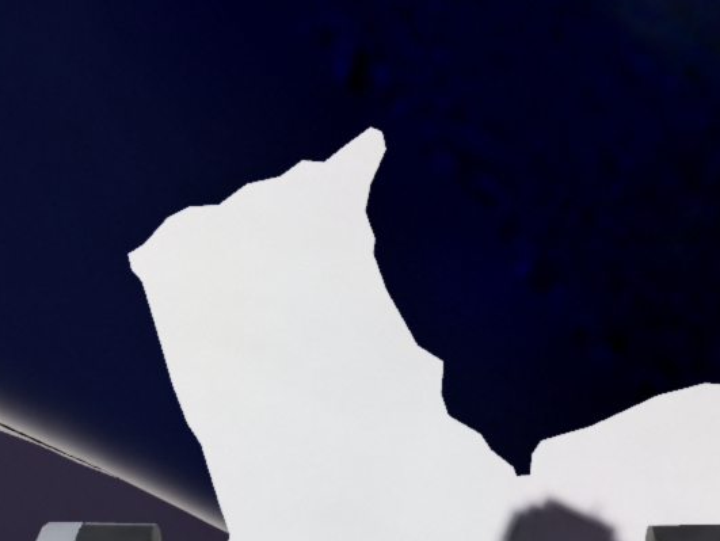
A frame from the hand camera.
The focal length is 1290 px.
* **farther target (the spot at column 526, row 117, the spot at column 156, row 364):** spot at column 156, row 364
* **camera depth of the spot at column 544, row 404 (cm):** 36.8
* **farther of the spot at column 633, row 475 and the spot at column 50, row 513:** spot at column 50, row 513
